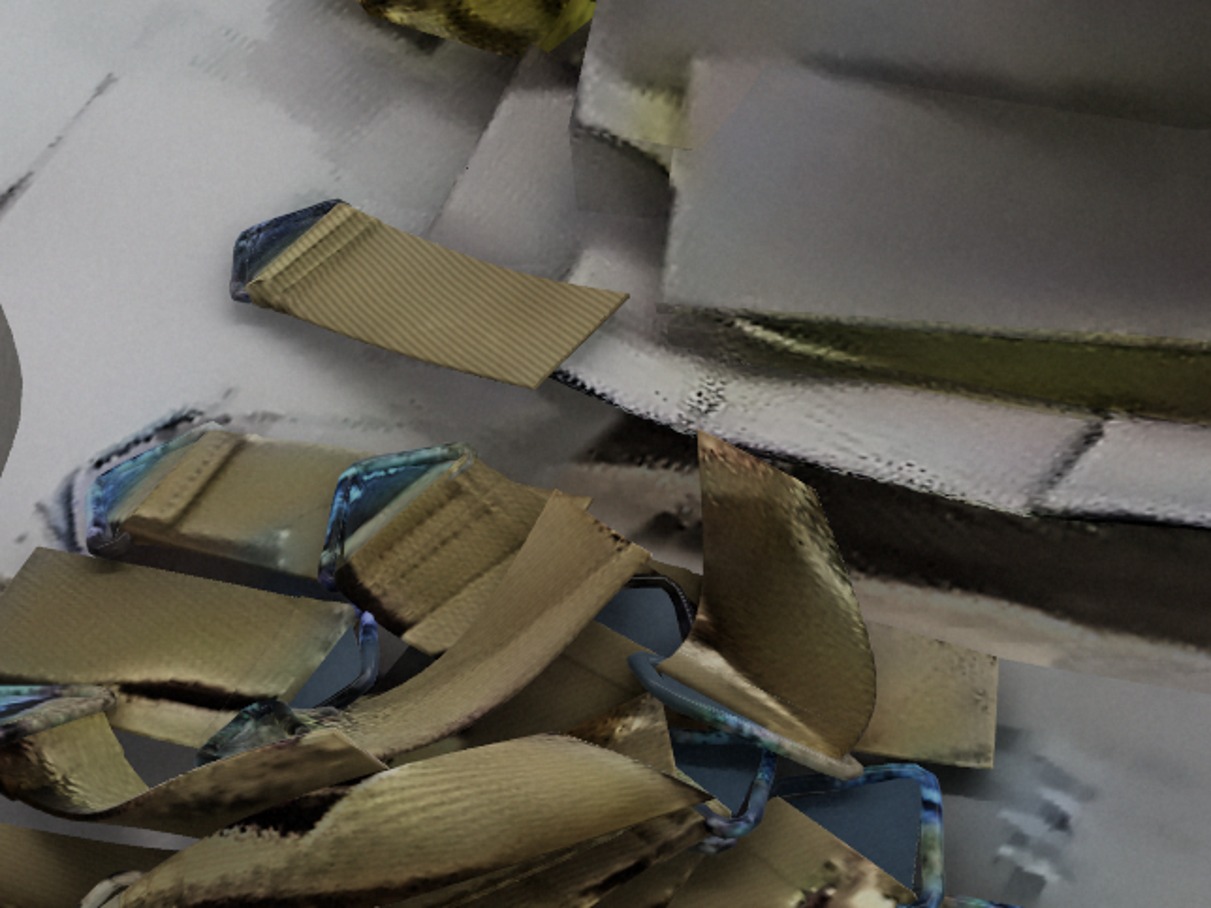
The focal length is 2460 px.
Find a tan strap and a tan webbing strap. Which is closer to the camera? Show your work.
Tan strap: at (390, 831), depth: about 48.4 cm
Tan webbing strap: at (540, 322), depth: about 62.4 cm
Compare the depths: 48.4 < 62.4
Answer: tan strap
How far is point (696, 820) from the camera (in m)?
0.508
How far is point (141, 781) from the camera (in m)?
0.540
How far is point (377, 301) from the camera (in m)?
0.651
